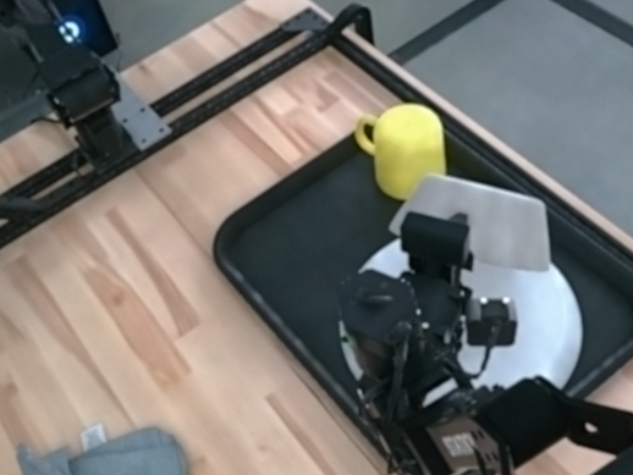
Along the viewing direction, how far away is the yellow mug at 395,142?
=> 97.3 cm
What is the distance between the spot at 512,114 and the yellow mug at 395,142, measured point to point?
=> 134.6 cm
Which one is less deep in the scene, the spot at 618,38 or the spot at 215,330?
=> the spot at 215,330
depth from camera for the spot at 512,114
=> 222.9 cm
Depth reading at the spot at 159,183?
=> 111.5 cm
How far off is the spot at 607,365 from the spot at 585,150?
=> 137.4 cm
Is the distance from the camera to the spot at 312,21 greater than the distance to the spot at 607,365?
=> yes
Would you say the spot at 585,150 sits under 100 cm away from the camera?
=> no
